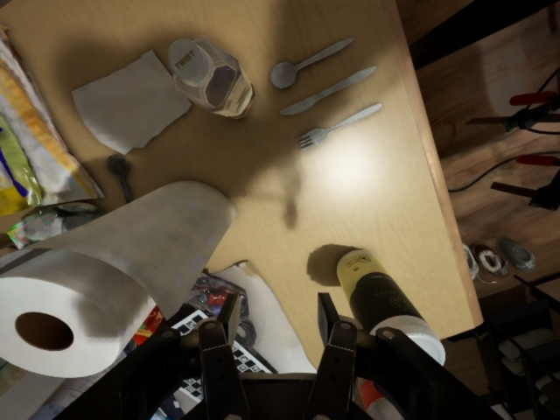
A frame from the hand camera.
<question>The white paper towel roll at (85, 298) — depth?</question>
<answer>Roughly 19.2 cm.</answer>
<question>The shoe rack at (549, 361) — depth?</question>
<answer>Roughly 106.4 cm.</answer>
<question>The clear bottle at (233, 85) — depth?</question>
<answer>Roughly 25.2 cm.</answer>
